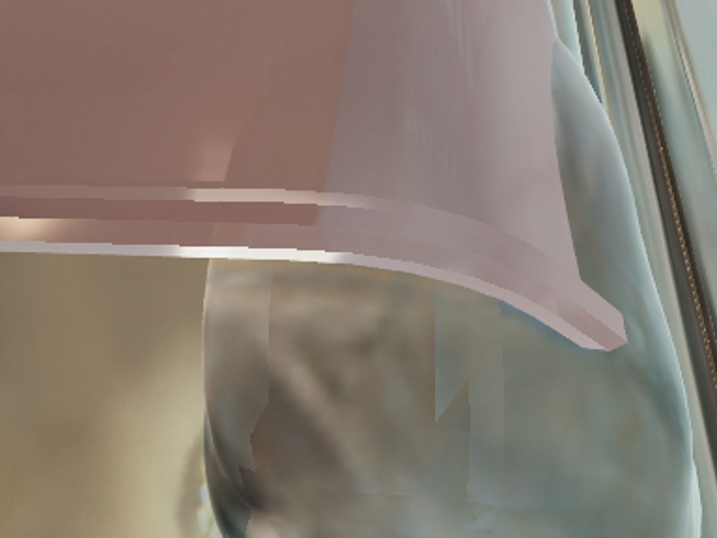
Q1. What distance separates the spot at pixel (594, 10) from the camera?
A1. roughly 24.3 centimetres

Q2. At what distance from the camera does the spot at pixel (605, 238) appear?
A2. roughly 6.7 centimetres

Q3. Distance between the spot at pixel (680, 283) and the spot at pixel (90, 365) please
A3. roughly 18.8 centimetres

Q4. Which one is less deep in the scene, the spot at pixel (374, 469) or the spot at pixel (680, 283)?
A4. the spot at pixel (374, 469)

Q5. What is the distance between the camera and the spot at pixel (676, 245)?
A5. roughly 18.3 centimetres

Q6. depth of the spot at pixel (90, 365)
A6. roughly 14.9 centimetres

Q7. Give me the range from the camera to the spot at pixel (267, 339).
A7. roughly 6.3 centimetres

